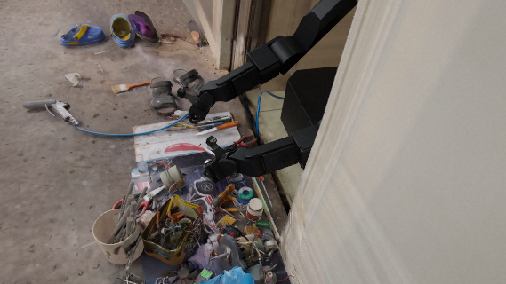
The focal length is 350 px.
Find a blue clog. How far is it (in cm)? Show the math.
Pixel: (86, 32)
Opposite edges: (62, 34), (104, 34)
Size in the image = 104 − 62 = 42 px
Physical size ≈ 20.0 cm
Distance = focal length × physical size / size in the image = 350 × 20.0 / 42 = 166.7 cm
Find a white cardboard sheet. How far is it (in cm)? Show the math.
Pixel: (186, 138)
Opposite edges: (136, 157), (239, 133)
Size in the image = √((239 − 136)² + (157 − 133)²) = 106 px
Physical size ≈ 40.7 cm
Distance = focal length × physical size / size in the image = 350 × 40.7 / 106 = 134.4 cm
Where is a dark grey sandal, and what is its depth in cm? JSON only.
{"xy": [170, 106], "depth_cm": 147.0}
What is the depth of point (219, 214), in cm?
115.8
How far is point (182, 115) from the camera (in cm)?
143.9
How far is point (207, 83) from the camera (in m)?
1.278
